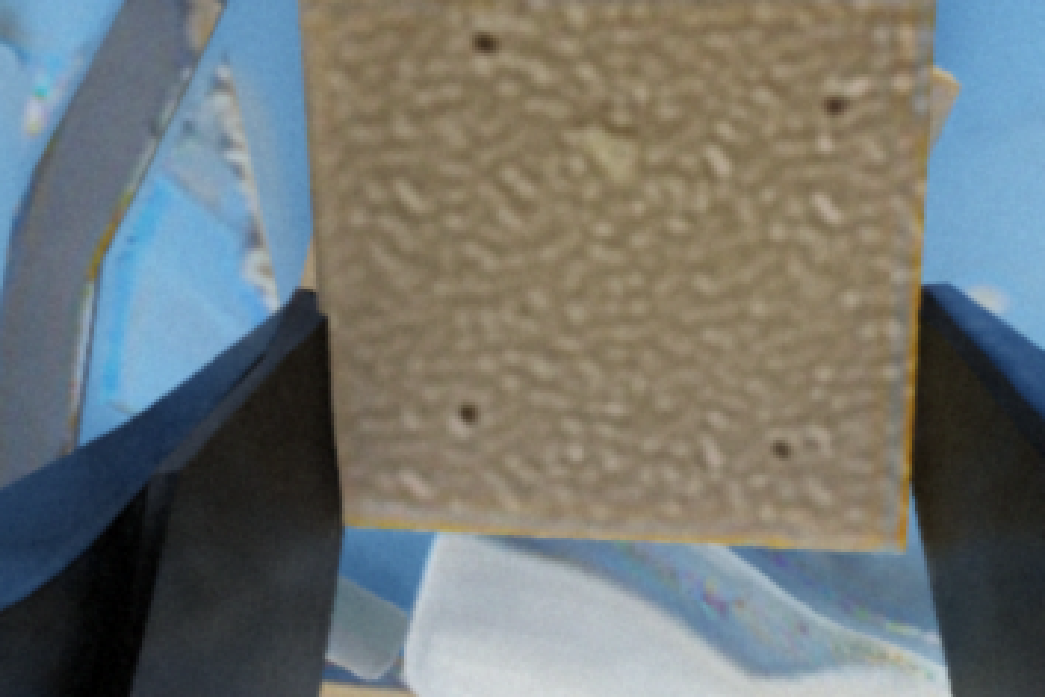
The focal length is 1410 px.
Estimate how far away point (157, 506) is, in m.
0.093
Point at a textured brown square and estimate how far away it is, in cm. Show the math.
Position in the image: (624, 175)
Endpoints: (313, 233), (920, 263)
Span in the image = sqrt((920 - 313)^2 + (263 - 233)^2) = 608 px
Actual span ≈ 5.9 cm
Distance from the camera = focal length * actual span / span in the image = 1410 * 5.9 / 608 = 13.7 cm
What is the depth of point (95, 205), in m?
0.159
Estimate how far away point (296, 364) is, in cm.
12.3
